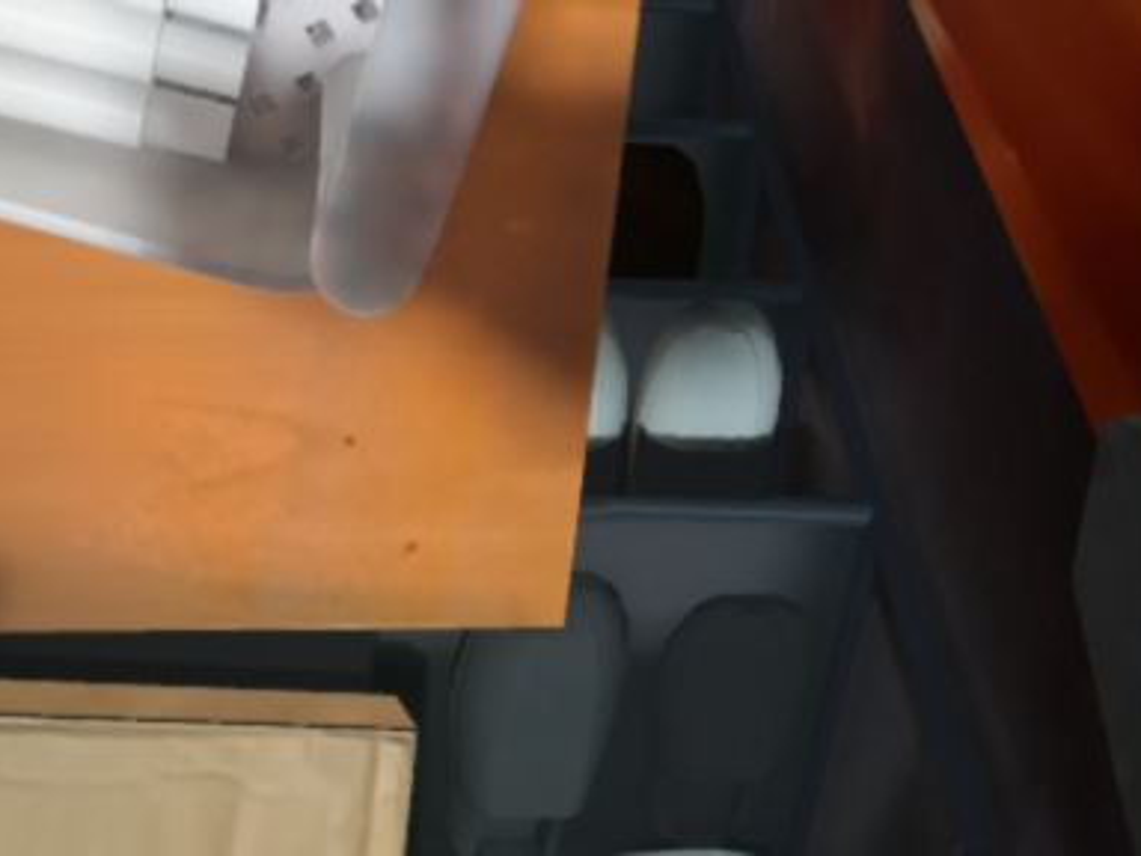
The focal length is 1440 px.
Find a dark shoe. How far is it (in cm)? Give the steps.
Position in the image: (696, 753)
Edge pixels: (651, 700), (789, 735)
Span in the image = sqrt((789 - 651)^2 + (735 - 700)^2) = 142 px
Real span ≈ 7.5 cm
Distance from the camera = focal length * real span / span in the image = 1440 * 7.5 / 142 = 76.1 cm
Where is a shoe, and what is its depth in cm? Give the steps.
Position in the image: (705, 453)
Edge pixels: (636, 396), (777, 403)
Span in the image = sqrt((777 - 636)^2 + (403 - 396)^2) = 141 px
Real span ≈ 8.0 cm
Distance from the camera = focal length * real span / span in the image = 1440 * 8.0 / 141 = 81.7 cm
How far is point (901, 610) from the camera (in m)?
0.616
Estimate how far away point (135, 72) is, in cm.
33.3
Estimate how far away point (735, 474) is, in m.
0.815
